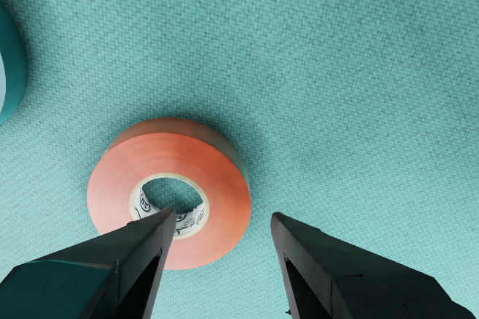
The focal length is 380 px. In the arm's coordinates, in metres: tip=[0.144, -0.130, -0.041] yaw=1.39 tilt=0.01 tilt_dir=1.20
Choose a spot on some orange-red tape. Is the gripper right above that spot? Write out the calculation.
Orange-red tape: pixel (155, 153)
Where the gripper would land: (224, 208)
Offset right in the picture ~ -0.029 m
Offset up in the picture ~ 0.027 m
Picture right, in the arm's axes = (cos(yaw), sin(yaw)) = (cos(1.39), sin(1.39)) = (0.180, 0.984)
Picture up, in the arm's axes = (-sin(yaw), cos(yaw)) = (-0.984, 0.180)
Move = offset right * picture right + offset up * picture up = -0.029 * (0.180, 0.984) + 0.027 * (-0.984, 0.180) = (-0.032, -0.024) m
New position = tip + move = (0.144, -0.130) + (-0.032, -0.024) = (0.112, -0.154) m
Distance to move = sqrt((-0.032)**2 + (-0.024)**2) = 0.040 m
Lined up (within 0.02 m)? 0.040 >= 0.02, so no
